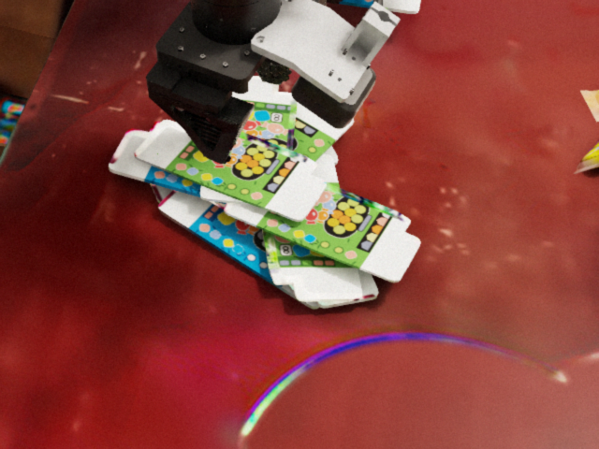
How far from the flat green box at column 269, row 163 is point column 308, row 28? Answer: 6.2 inches.
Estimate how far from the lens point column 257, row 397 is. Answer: 42.2 inches.
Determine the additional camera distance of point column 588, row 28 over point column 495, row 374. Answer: 8.9 inches.
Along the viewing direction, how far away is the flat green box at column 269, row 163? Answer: 46.2 inches.
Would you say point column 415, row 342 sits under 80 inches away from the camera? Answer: Yes.
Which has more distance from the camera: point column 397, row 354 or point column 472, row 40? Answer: Point column 472, row 40.
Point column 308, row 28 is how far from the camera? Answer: 40.9 inches.
